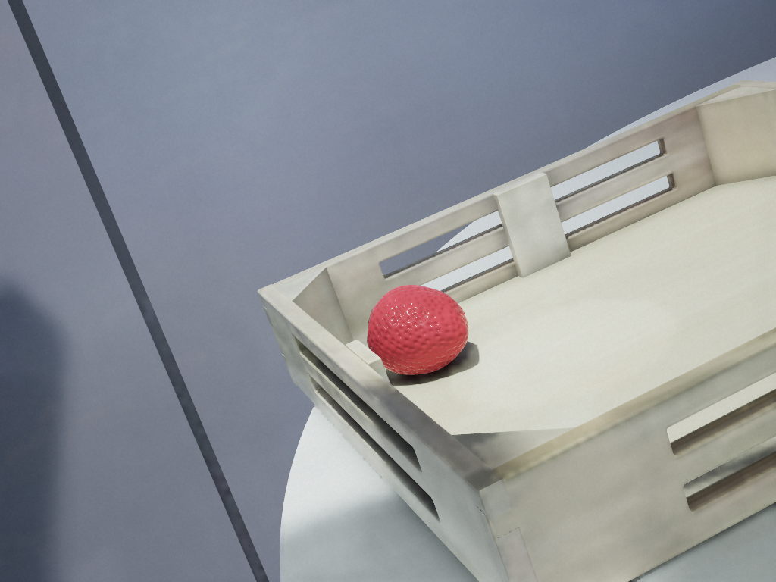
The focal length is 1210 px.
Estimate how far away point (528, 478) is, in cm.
35.7
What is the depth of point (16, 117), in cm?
119.5
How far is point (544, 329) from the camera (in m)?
0.570
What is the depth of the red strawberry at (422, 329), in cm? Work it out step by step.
Actual span ~ 4.6 cm
Edges: (368, 329), (468, 329)
Span in pixels = 468 - 368 = 100 px
Distance from the camera = focal length * actual span / span in pixels = 1210 * 4.6 / 100 = 55.7 cm
